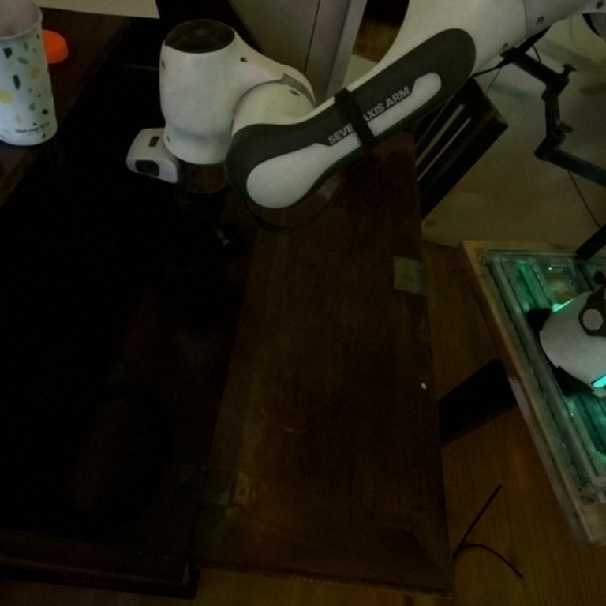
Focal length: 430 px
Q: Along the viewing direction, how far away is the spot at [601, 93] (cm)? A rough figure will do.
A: ~140 cm.
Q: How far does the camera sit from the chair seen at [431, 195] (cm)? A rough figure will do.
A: ~122 cm.
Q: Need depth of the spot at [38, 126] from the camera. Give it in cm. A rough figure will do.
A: ~43 cm.
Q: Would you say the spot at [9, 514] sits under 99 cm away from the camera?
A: Yep.
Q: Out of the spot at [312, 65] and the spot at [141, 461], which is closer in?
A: The spot at [141, 461].
